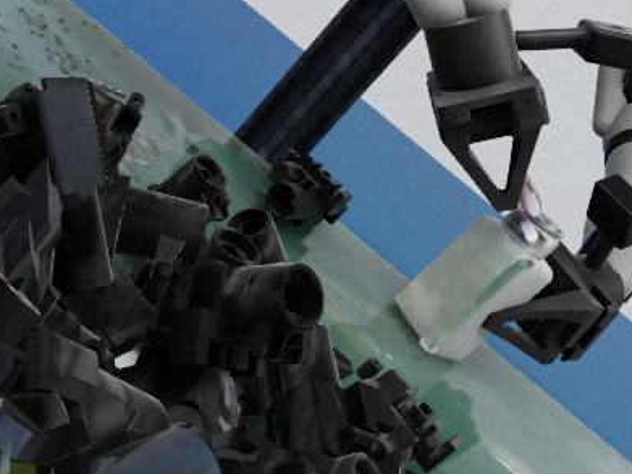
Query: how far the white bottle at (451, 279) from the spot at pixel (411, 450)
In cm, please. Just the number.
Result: 21.2
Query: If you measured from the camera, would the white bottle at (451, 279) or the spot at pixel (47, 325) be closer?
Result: spot at pixel (47, 325)
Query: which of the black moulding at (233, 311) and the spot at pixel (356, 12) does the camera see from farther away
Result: spot at pixel (356, 12)
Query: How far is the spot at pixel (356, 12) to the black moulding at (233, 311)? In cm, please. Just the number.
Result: 88.3
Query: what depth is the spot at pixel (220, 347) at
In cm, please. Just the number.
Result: 33.3
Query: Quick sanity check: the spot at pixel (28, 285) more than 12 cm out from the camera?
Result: Yes
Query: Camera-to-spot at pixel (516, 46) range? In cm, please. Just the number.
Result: 58.4
